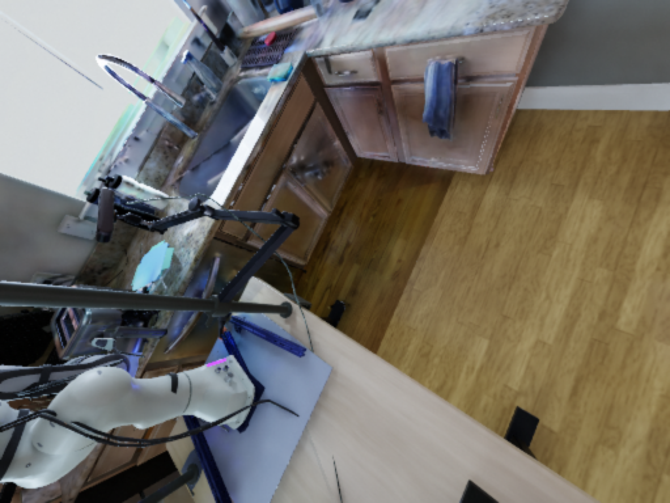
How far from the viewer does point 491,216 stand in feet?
4.260

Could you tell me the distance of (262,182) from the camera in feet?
3.482

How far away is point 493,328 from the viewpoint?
114.9cm

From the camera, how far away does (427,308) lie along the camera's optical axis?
1.306 m

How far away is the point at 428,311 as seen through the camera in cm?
129.9

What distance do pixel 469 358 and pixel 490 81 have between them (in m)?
1.273

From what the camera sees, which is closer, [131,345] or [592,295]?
[131,345]

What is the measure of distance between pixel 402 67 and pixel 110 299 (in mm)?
1194

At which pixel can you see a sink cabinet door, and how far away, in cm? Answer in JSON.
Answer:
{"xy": [325, 178], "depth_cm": 146.2}

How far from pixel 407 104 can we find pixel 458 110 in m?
0.238

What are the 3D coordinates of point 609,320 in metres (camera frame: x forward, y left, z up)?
(0.986, -1.262, -0.316)

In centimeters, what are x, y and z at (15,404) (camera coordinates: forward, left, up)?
(95.3, 142.3, -67.8)

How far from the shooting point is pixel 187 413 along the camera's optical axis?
1.974 ft

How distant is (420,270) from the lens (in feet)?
4.530

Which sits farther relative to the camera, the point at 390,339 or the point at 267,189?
the point at 390,339

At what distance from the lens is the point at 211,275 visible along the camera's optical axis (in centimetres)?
96.9

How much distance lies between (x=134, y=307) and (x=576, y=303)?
1671 millimetres

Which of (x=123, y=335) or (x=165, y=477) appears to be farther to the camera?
(x=165, y=477)
